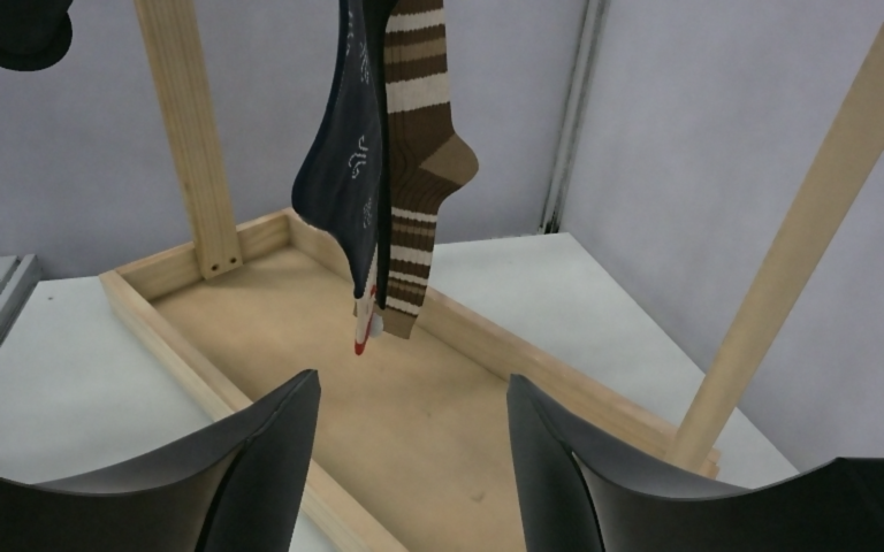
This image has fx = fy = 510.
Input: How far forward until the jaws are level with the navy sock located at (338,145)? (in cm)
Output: approx. 13.5 cm
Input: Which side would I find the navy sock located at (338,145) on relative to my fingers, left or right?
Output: left
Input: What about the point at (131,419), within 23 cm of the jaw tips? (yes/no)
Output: no
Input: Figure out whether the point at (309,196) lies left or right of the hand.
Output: left
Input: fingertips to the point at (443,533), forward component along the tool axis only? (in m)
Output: approx. 0.055 m
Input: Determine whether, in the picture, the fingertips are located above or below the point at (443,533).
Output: above
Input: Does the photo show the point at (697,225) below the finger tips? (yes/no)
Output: no
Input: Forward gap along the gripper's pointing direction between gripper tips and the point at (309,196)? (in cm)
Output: approx. 10.2 cm
